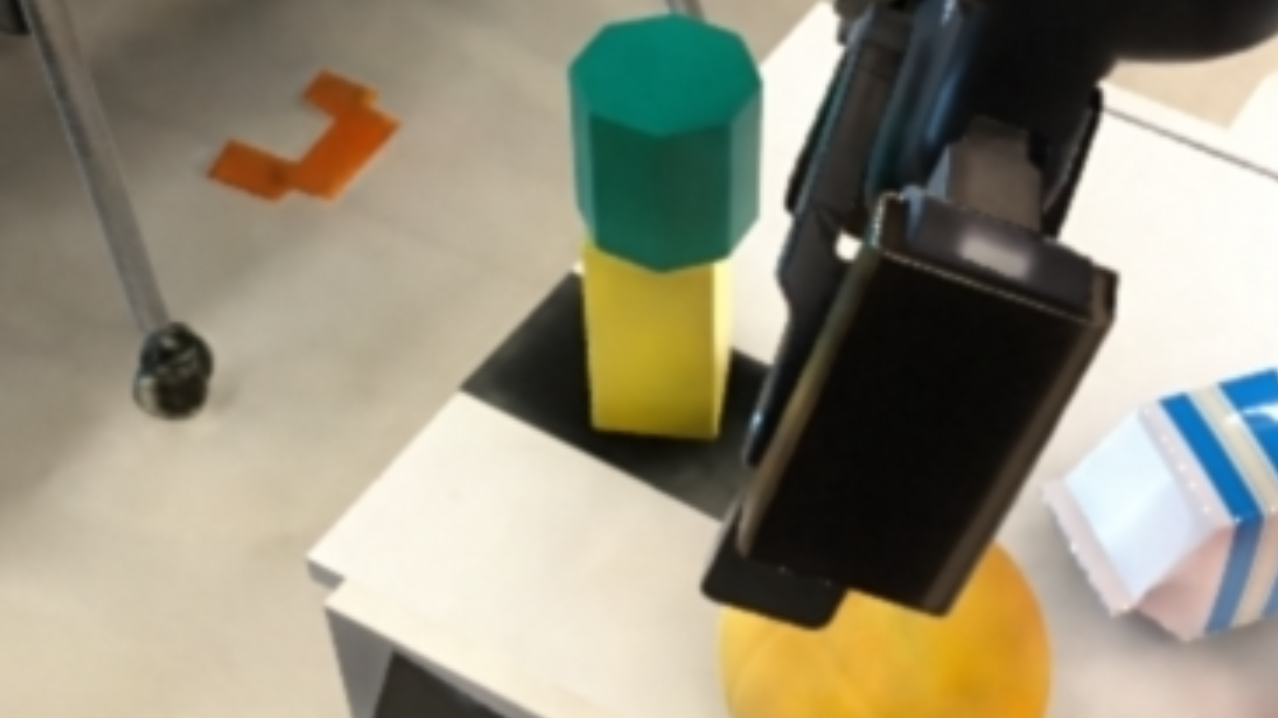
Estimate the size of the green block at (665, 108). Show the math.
Actual size ≈ 5.4 cm
Edges: (665, 14), (665, 272)
Size in the image = 272 - 14 = 258 px
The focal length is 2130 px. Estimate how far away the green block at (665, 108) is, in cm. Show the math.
Distance = focal length · actual size / size in the image = 2130 · 5.4 / 258 = 44.6 cm
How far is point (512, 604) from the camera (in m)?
0.476
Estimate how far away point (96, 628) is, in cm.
145.7
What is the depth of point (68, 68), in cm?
134.9
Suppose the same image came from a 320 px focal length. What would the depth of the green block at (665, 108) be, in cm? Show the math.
Distance = focal length · actual size / size in the image = 320 · 5.4 / 258 = 6.7 cm
